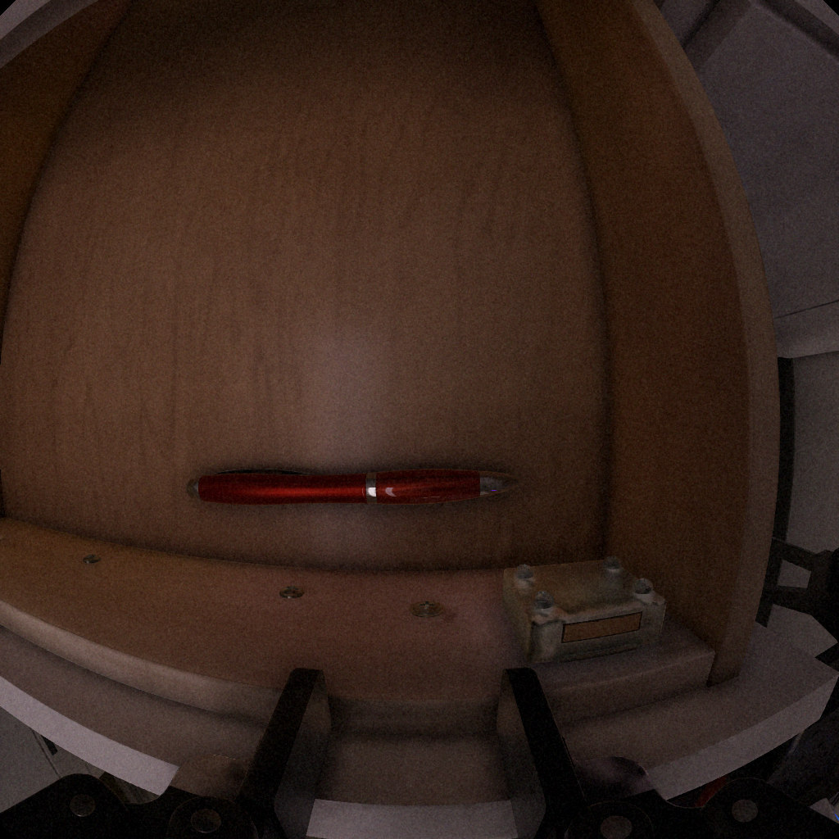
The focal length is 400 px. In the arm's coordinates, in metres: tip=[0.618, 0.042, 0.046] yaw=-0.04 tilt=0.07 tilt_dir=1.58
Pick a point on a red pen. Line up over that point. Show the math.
Red pen: at (289, 483)
Where the gripper would land: (416, 615)
Error right in the picture ≈ -0.048 m
Error up in the picture ≈ 0.038 m
Picture right, in the arm's axes = (cos(yaw), sin(yaw)) = (cos(-0.04), sin(-0.04)) = (0.999, -0.040)
Picture up, in the arm's axes = (-sin(yaw), cos(yaw)) = (0.040, 0.999)
Move = error right × picture right + error up × picture up = -0.048 × (0.999, -0.040) + 0.038 × (0.040, 0.999) = (-0.046, 0.040) m
Goal = tip + move = (0.618, 0.042) + (-0.046, 0.040) = (0.572, 0.082) m
Length of the move = √((-0.046)² + 0.040²) = 0.061 m
Lined up before the move (within 0.02 m)? 0.061 ≥ 0.02, so no
